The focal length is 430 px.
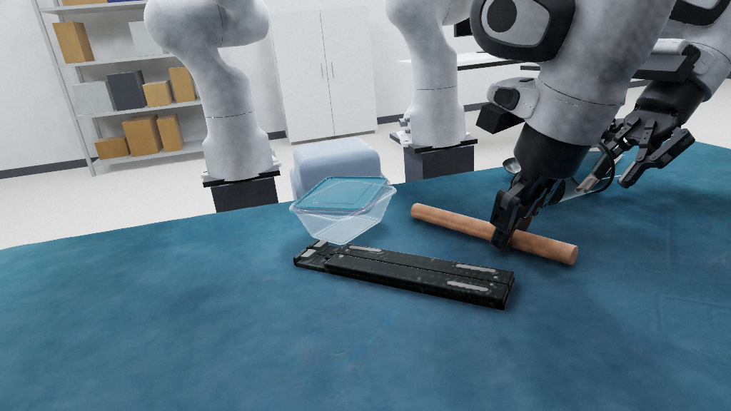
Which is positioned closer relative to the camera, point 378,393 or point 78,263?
point 378,393

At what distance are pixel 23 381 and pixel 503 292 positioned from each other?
0.486 meters

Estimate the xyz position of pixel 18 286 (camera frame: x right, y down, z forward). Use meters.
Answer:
(-0.485, 0.113, 0.595)

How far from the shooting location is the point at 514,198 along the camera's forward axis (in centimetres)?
47.6

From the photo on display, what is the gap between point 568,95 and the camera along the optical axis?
1.373 feet

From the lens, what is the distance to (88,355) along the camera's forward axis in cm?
44.1

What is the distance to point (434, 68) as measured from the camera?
0.999 m

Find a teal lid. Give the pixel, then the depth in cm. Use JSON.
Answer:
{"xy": [359, 196], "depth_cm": 61.8}

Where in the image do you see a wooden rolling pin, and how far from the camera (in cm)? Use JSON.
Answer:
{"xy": [458, 220], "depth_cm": 61.6}

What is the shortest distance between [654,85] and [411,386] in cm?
58.4

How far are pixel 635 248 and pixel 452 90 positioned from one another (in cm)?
60.8

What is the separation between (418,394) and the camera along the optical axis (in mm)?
355

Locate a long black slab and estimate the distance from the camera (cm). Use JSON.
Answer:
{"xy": [326, 259], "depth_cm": 57.0}

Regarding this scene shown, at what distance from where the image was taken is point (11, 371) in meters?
0.430

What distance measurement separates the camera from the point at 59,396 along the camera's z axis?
391mm

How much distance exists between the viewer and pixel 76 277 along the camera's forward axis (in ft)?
1.986

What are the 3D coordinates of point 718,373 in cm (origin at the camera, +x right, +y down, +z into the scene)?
(28.7, 13.7, 34.7)

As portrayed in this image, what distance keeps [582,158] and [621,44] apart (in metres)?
0.127

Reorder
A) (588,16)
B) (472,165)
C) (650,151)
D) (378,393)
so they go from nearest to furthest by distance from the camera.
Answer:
(378,393)
(588,16)
(650,151)
(472,165)

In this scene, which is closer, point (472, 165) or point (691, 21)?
point (691, 21)
